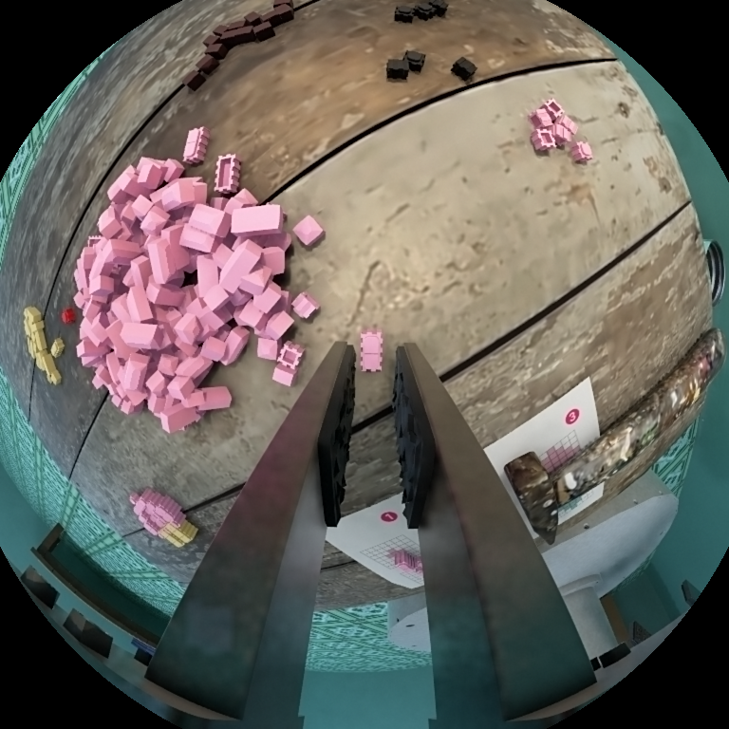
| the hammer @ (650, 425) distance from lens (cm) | 9.5 |
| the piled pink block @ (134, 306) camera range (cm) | 7.5 |
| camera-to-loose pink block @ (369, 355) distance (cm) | 10.2 |
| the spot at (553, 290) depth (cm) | 9.6 |
